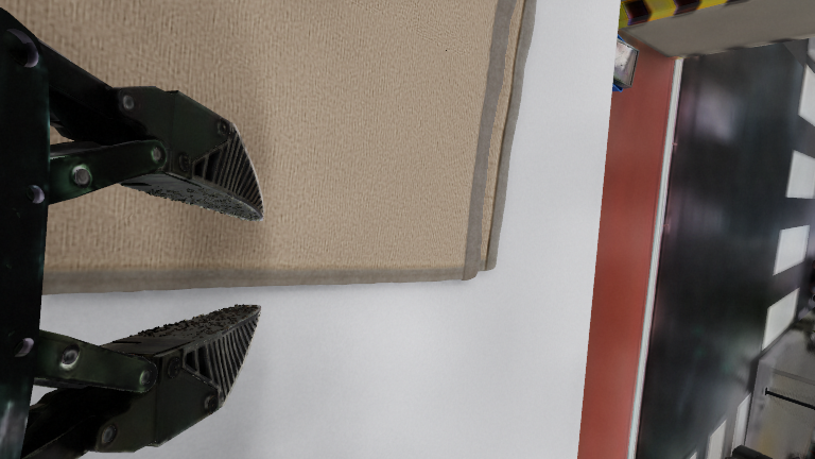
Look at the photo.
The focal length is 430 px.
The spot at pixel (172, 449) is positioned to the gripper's left.
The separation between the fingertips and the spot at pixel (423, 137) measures 15.3 cm.
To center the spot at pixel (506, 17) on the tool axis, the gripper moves 13.6 cm to the right and 19.1 cm up.
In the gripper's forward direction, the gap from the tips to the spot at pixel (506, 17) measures 13.9 cm.
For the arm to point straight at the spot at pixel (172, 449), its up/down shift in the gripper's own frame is 10.1 cm down.
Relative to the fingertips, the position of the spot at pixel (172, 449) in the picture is lower.
